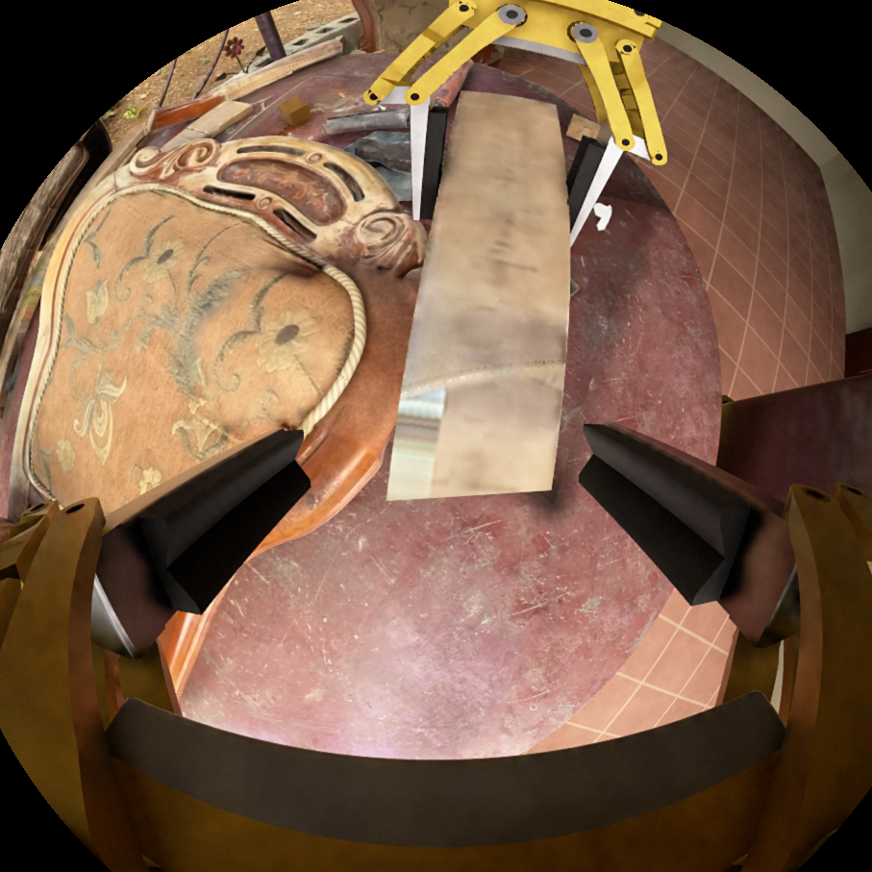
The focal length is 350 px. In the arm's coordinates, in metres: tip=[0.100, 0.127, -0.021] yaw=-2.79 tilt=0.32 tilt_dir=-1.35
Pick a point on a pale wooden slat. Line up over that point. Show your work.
Pale wooden slat: pixel (506, 175)
Where the gripper would land: (442, 444)
Offset right in the image ≈ 0.036 m
Offset up in the image ≈ 0.150 m
Image right, in the arm's axes = (cos(yaw), sin(yaw)) = (cos(-2.79), sin(-2.79)) = (-0.939, -0.344)
Image up, in the arm's axes = (-sin(yaw), cos(yaw)) = (0.344, -0.939)
Move = offset right × image right + offset up × image up = 0.036 × (-0.939, -0.344) + 0.150 × (0.344, -0.939) = (0.018, -0.153) m
Goal = tip + move = (0.100, 0.127) + (0.018, -0.153) = (0.118, -0.026) m
Length of the move = √(0.018² + (-0.153)²) = 0.154 m
Lined up before the move (within 0.02 m)? 0.154 ≥ 0.02, so no
